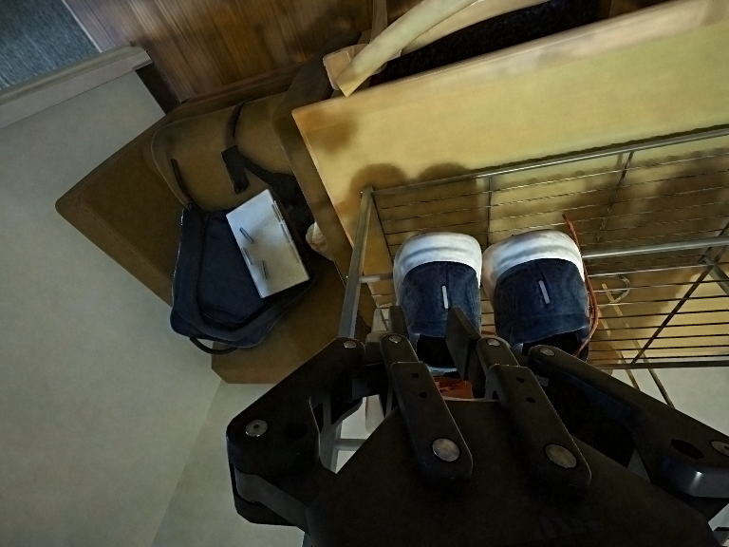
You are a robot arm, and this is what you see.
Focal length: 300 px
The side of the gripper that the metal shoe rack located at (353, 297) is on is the left.
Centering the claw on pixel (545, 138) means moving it 229 mm to the right and 137 mm up.
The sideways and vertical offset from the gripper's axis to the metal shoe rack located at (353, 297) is 53 mm to the left and 61 mm down.
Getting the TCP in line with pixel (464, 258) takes 57 mm to the right and 6 mm up.
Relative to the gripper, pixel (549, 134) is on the right.
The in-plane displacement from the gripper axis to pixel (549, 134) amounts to 232 mm to the right and 142 mm up.
